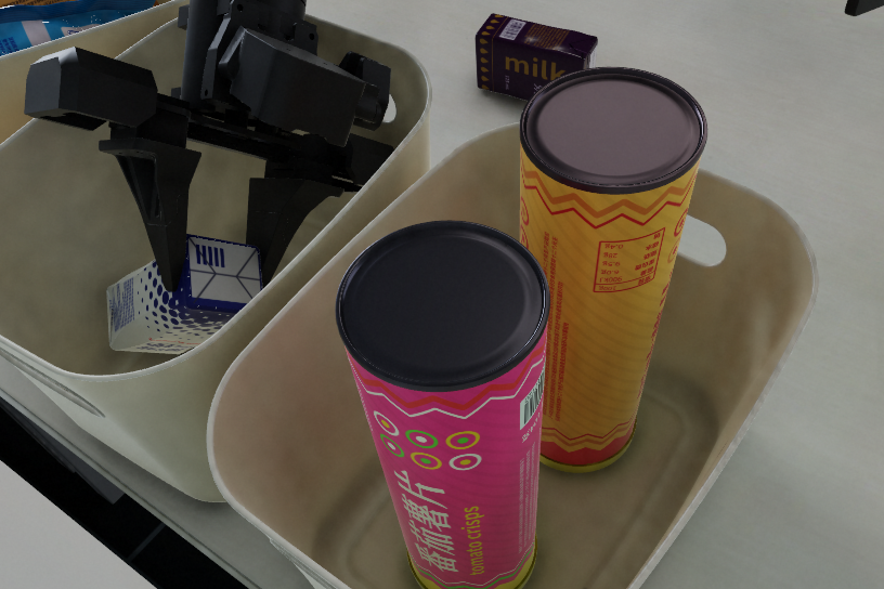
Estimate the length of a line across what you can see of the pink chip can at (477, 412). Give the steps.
True span ≈ 6.4 cm
Edges: (362, 405), (541, 417)
Span in pixels = √((541 - 362)² + (417 - 405)²) = 179 px
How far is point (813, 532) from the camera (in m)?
0.419
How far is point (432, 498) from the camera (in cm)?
29.2
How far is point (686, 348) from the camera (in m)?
0.445
